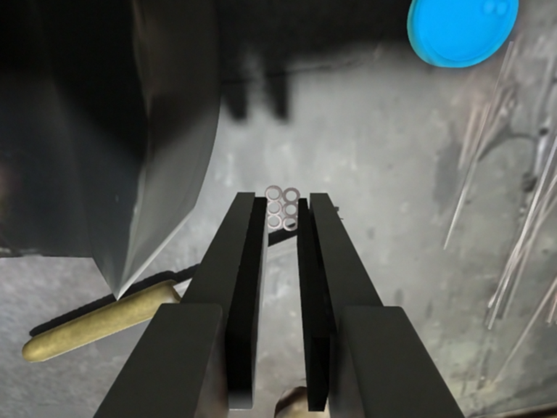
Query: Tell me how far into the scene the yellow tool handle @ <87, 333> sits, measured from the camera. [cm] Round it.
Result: 15 cm
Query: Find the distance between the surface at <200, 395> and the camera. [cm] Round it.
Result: 3 cm
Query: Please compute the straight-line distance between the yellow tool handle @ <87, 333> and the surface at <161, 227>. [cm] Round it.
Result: 8 cm
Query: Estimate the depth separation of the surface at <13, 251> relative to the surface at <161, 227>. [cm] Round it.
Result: 3 cm
